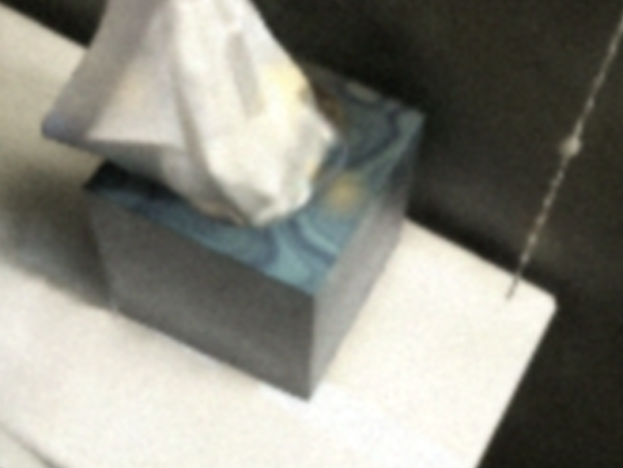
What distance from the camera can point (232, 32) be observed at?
354 mm

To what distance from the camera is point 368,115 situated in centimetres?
45.9

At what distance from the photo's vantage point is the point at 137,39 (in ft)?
1.142

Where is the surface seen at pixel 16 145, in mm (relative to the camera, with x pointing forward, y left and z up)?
(599, 166, 54)

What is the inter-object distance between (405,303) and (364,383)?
54 millimetres

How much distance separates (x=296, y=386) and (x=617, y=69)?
0.235 m

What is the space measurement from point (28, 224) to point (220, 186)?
0.671 ft

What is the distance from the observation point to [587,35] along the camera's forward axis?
39.9cm

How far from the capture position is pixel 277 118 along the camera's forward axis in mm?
401

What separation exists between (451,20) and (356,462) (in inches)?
9.25

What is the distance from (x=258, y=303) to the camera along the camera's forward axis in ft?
1.456

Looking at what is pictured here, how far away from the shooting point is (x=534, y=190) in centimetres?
50.8

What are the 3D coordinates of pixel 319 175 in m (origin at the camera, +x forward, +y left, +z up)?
(0.436, -0.005, 0.027)

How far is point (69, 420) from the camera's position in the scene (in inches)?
20.40

